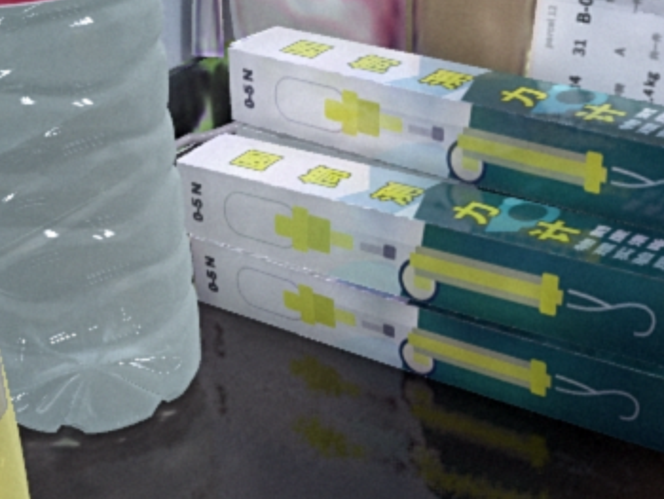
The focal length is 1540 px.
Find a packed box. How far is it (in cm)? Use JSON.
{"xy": [545, 251], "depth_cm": 52.1}
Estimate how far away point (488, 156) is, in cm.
55.9
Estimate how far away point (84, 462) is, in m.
0.544
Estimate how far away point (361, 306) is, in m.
0.576
